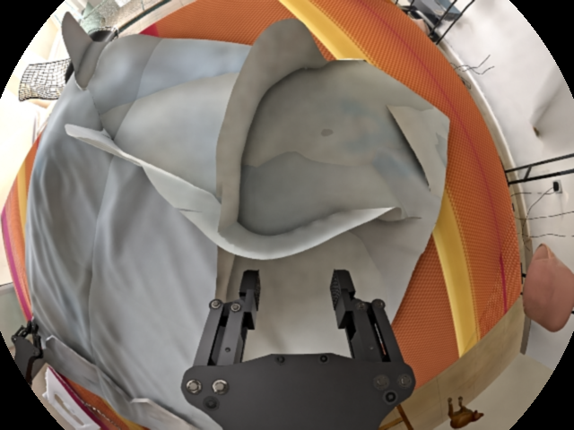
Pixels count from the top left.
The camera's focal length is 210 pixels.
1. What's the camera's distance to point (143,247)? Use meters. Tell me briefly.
Maybe 0.230 m.
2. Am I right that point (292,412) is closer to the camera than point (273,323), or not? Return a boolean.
true
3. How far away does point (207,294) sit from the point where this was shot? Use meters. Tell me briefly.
0.230 m, roughly.
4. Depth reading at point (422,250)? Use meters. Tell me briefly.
Around 0.214 m.
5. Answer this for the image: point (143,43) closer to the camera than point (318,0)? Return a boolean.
true
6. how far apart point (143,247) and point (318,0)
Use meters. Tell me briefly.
My estimate is 0.479 m.
